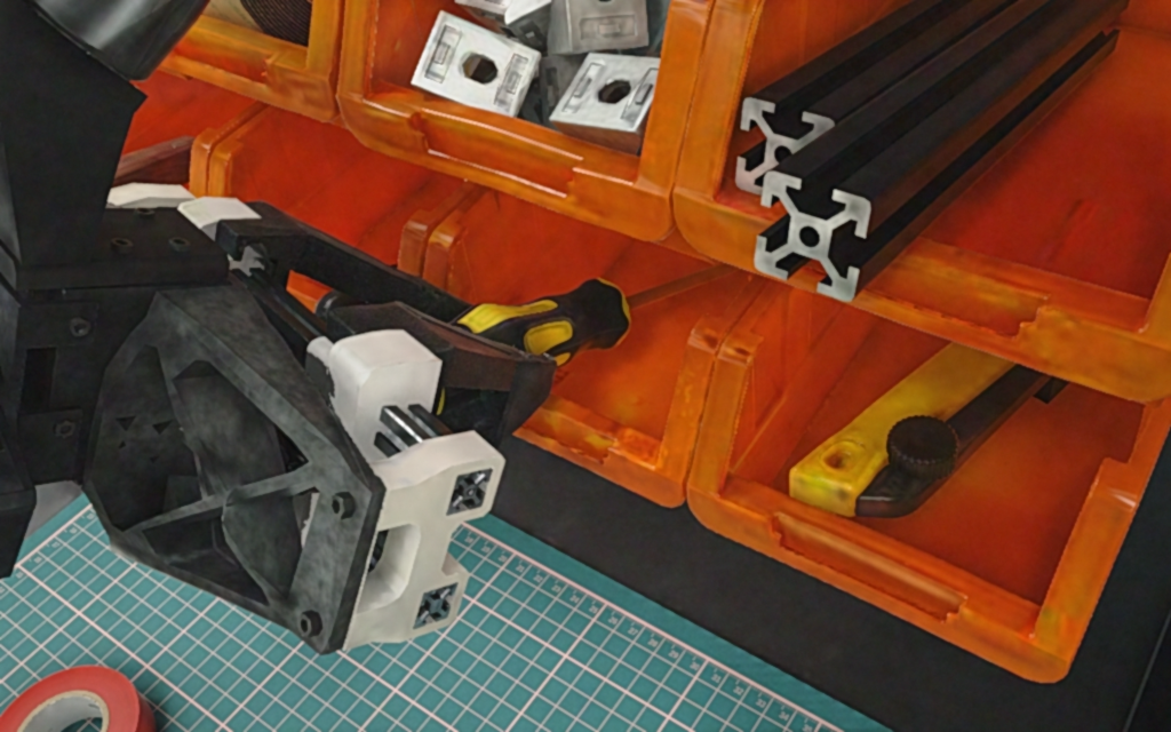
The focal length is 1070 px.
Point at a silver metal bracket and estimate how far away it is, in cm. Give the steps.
Position in the image: (504, 95)
Opposite edges: (425, 49), (526, 90)
Size in the image = √((526 - 425)² + (90 - 49)²) = 109 px
Actual size ≈ 2.8 cm
Distance = focal length × actual size / size in the image = 1070 × 2.8 / 109 = 27.5 cm
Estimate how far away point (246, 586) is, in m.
0.230
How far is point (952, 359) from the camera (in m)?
0.317
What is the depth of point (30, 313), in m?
0.200
